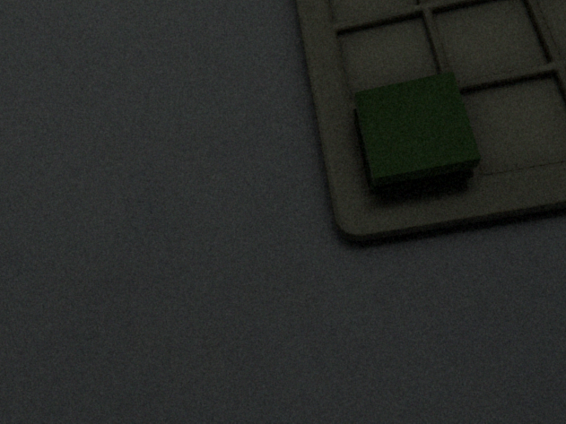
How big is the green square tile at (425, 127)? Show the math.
True size ≈ 2.5 cm
Edge pixels: (365, 140), (468, 118)
Size in the image = √((468 - 365)² + (140 - 118)²) = 105 px
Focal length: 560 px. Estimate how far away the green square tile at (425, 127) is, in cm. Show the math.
Depth = focal length · true size / size in the image = 560 · 2.5 / 105 = 13.3 cm
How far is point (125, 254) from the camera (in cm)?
16.4
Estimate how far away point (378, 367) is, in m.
0.136
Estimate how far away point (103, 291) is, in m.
0.161
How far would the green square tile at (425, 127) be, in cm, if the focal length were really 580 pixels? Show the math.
Depth = focal length · true size / size in the image = 580 · 2.5 / 105 = 13.8 cm
